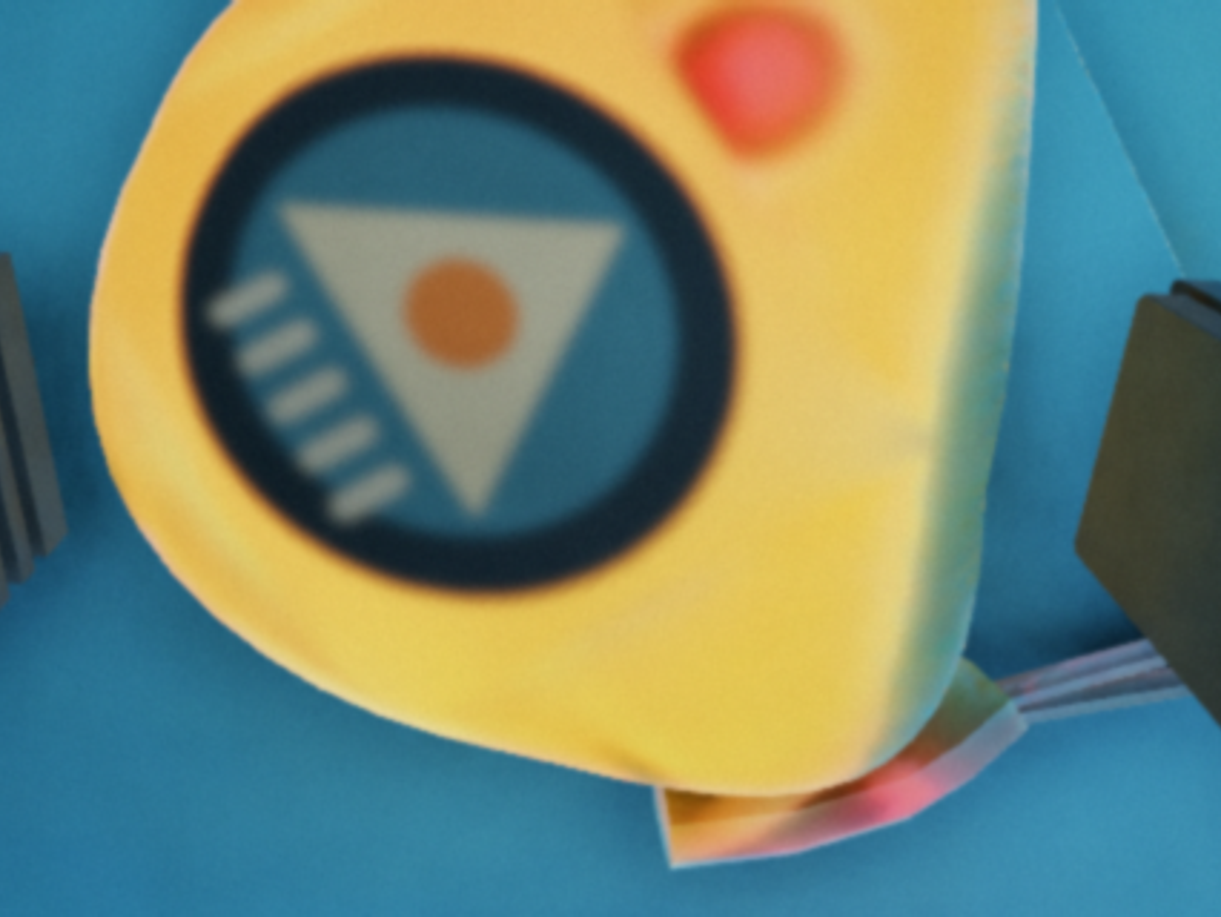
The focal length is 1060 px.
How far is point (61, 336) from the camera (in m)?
0.100
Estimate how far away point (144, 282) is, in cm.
6.6
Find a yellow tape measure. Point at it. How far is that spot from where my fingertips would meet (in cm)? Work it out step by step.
Where the fingertips would meet: pixel (568, 414), depth ≈ 8.4 cm
Yellow tape measure: pixel (709, 442), depth ≈ 6.5 cm
Forward = object depth − fingertip depth = 6.5 − 8.4 = -1.9 cm
Right of the fingertips ≈ 0.9 cm
Down from the fingertips ≈ 0.3 cm
Distance = √(forward² + right² + down²) = √((-1.9)² + 0.9² + 0.3²) = 2.1 cm
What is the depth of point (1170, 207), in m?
0.112
